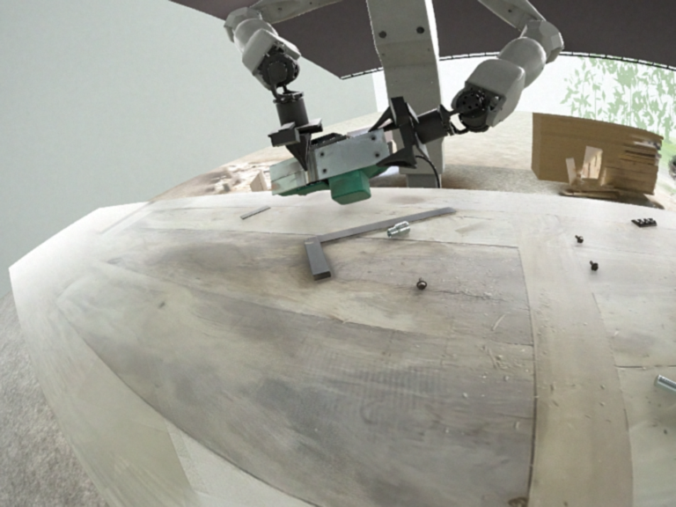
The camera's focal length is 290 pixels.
Query: Can you tell how far the spot at [291, 10] is from the camera, in centimetres? Just the number.
Result: 71.8
Query: At what distance from the camera does the spot at [231, 23] appear, in centimetres? Just the number.
Result: 61.2
Query: Which is further into the scene, the spot at [298, 103] or the spot at [345, 165]?
Result: spot at [345, 165]
Query: Distance of the spot at [290, 104] from camera < 40 cm? (Y/N)
Result: N
Query: how far away is the spot at [344, 198] from the camera in this shot
Answer in centimetres. Just the number.
Result: 61.7
Query: From this vantage point, how far off is the spot at [297, 156], in centimetres? Just the number.
Result: 56.4
Query: Measure how far the spot at [297, 156] and the spot at [231, 23] are from each other. Answer in centimetres. Just the number.
Result: 50.9
Query: For the log: distance between the spot at [290, 104] and the spot at [291, 10], in centimetres? Just the number.
Result: 56.3
